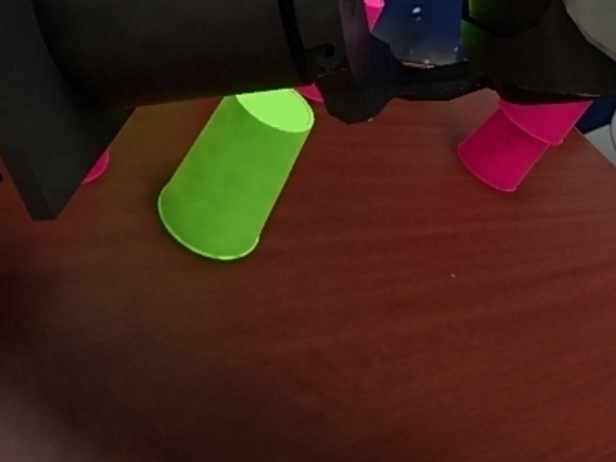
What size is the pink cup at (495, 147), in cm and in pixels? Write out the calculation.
Real size ≈ 5.4 cm
Edges: (474, 131), (528, 172)
Size in the image = √((528 − 474)² + (172 − 131)²) = 68 px
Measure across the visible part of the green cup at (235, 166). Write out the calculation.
Real size ≈ 4.8 cm
Edges: (192, 146), (280, 188)
Size in the image = √((280 − 192)² + (188 − 146)²) = 98 px
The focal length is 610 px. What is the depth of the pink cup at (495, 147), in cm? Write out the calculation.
Distance = focal length × real size ÷ size in the image = 610 × 5.4 ÷ 68 = 48.4 cm
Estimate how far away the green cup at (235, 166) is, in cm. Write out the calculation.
Distance = focal length × real size ÷ size in the image = 610 × 4.8 ÷ 98 = 29.9 cm
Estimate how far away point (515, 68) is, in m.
0.125
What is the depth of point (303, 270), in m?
0.342
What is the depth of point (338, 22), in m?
0.118
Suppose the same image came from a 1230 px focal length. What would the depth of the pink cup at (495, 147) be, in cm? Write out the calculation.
Distance = focal length × real size ÷ size in the image = 1230 × 5.4 ÷ 68 = 97.7 cm
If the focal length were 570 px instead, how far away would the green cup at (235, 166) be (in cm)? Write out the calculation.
Distance = focal length × real size ÷ size in the image = 570 × 4.8 ÷ 98 = 27.9 cm
